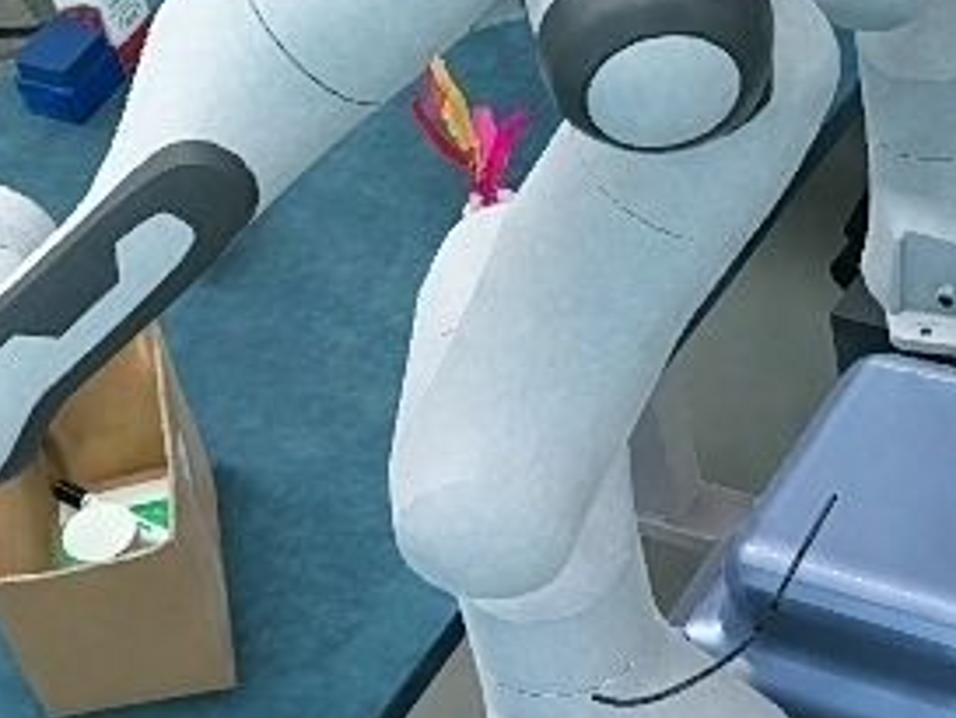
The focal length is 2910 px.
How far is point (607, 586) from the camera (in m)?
1.650
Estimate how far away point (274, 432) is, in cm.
214.3
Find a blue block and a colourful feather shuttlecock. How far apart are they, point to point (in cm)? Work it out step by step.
Blue block: at (71, 68), depth ≈ 243.4 cm
Colourful feather shuttlecock: at (485, 138), depth ≈ 221.7 cm
Offset in the image plane ≈ 32.7 cm
Depth offset = 243.4 - 221.7 = 21.7 cm
Straight-line distance = sqrt(offset in the image plane^2 + depth offset^2) = sqrt(32.7^2 + 21.7^2) = 39.2 cm
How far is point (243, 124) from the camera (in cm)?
135.4
